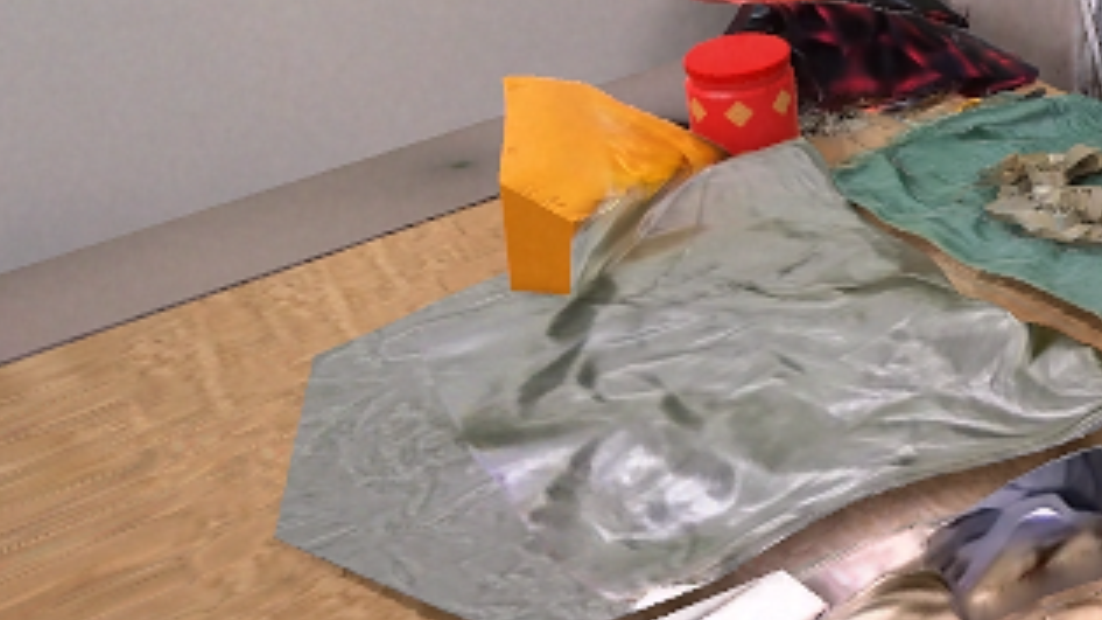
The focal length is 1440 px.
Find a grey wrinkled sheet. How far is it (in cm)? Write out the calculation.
Location: (802, 320)
Opposite edges: (285, 542), (948, 280)
Span in the image = √((948 − 285)² + (542 − 280)²) = 713 px
Real span ≈ 85.8 cm
Depth = focal length × real span / span in the image = 1440 × 85.8 / 713 = 173.3 cm
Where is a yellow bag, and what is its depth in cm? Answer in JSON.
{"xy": [571, 152], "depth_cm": 196.3}
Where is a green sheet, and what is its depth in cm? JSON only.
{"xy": [932, 180], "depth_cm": 212.9}
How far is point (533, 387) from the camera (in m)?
1.793
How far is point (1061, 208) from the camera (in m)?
1.937
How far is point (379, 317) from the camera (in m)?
1.994
